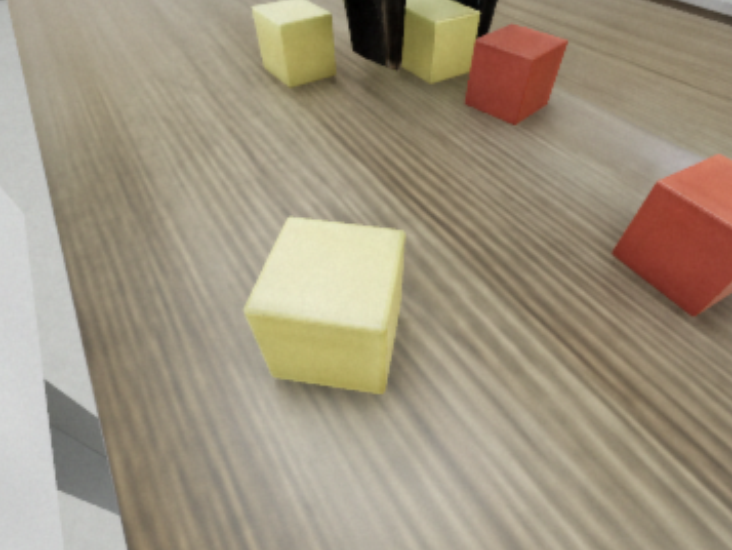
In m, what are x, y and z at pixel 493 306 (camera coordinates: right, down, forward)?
(0.037, 0.010, 0.111)

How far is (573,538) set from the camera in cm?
7.3

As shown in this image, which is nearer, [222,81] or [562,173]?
[562,173]

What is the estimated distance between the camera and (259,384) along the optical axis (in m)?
0.097

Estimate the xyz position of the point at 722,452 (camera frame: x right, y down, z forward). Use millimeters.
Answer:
(80, 40, 82)

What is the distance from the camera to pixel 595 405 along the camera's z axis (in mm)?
91

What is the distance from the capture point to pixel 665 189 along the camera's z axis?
102mm

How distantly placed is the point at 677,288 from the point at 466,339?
0.063m

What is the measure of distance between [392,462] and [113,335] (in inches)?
3.16

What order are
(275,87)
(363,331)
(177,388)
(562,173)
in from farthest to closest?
(275,87)
(562,173)
(177,388)
(363,331)

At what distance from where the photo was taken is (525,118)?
182mm

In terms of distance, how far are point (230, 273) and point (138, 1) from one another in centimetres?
28.6

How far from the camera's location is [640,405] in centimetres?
9.0

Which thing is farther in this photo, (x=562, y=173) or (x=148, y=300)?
(x=562, y=173)

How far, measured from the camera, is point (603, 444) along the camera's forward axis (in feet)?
0.277

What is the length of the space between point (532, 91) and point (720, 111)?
0.100 m

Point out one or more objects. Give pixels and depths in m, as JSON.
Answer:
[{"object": "red cube", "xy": [505, 85], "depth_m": 0.172}, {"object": "yellow cube", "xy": [353, 300], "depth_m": 0.078}]

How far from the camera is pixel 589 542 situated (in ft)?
0.237
